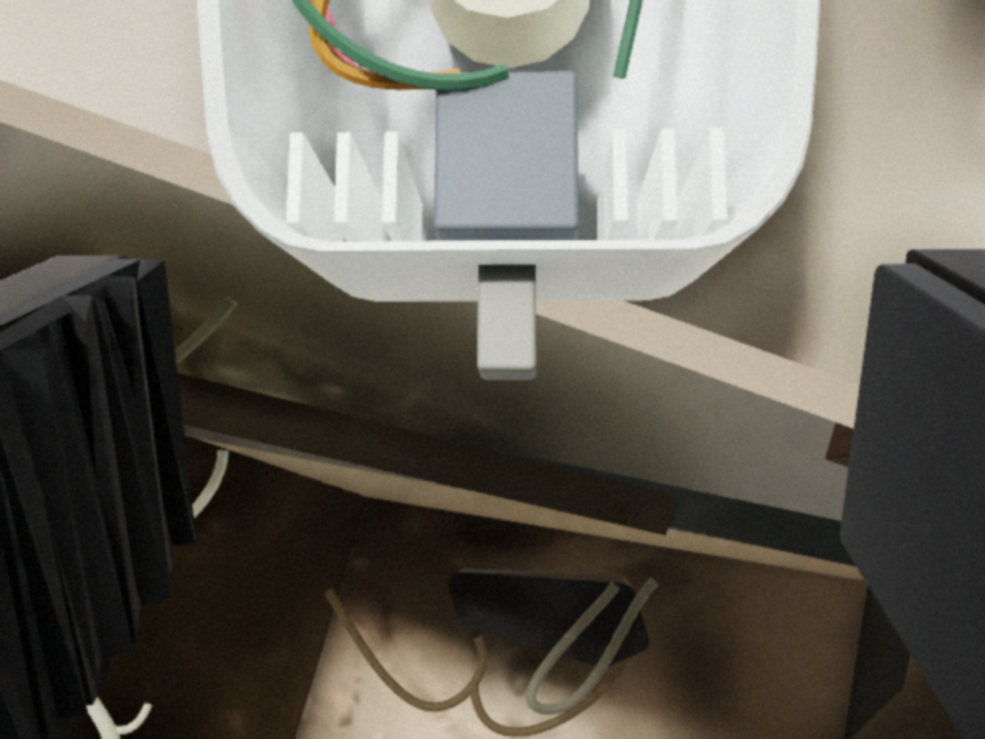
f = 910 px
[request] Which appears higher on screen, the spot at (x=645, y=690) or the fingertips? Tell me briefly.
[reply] The fingertips are higher in the photo.
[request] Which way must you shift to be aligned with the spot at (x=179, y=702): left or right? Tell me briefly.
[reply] From what I can see, left.
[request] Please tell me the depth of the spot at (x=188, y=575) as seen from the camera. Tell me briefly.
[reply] About 42.1 centimetres from the camera.
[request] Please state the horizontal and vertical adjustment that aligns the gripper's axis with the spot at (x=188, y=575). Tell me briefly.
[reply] Correction is 15.3 centimetres left and 20.3 centimetres down.
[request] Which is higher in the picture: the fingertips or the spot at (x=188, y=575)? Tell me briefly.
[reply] In the picture, the fingertips appear higher than the spot at (x=188, y=575).
